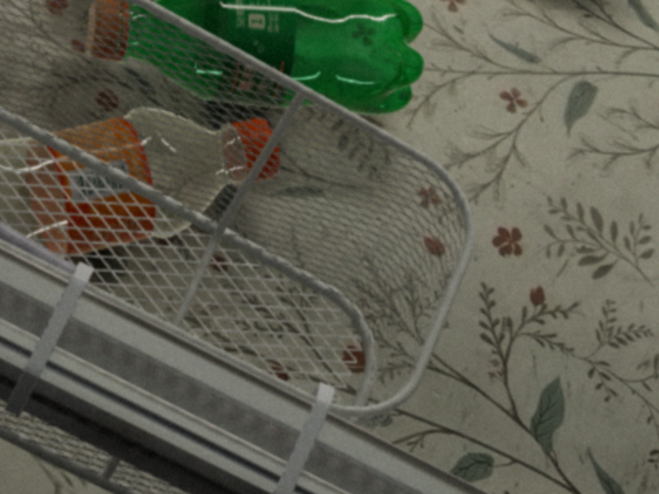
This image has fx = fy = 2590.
Q1. What depth would a depth sensor at the camera report for the white mesh basket at (77, 468)? I need it in feet. No need to be exact. Digits only.
A1. 3

Q2. The spot at pixel (578, 449): more than 2.3ft from the lens or not?
A2. yes

Q3. What's the z-distance of the spot at pixel (460, 472) from the camera? I need it in feet. No need to be exact. Digits only.
A3. 4

Q4. What's the depth of the spot at pixel (548, 493) in this frame? I need it in feet. No need to be exact. Digits only.
A4. 4

Q5. Find the distance between the spot at pixel (468, 305) and the camera. I need it in feet. No need to be exact. Digits only.
A5. 4

Q6. Along the viewing direction, how far away is the spot at pixel (567, 467)? I need it in feet. No need to be exact. Digits only.
A6. 4

Q7. What depth would a depth sensor at the camera report for the spot at pixel (378, 434)? I need it in feet. No need to be exact. Digits only.
A7. 4

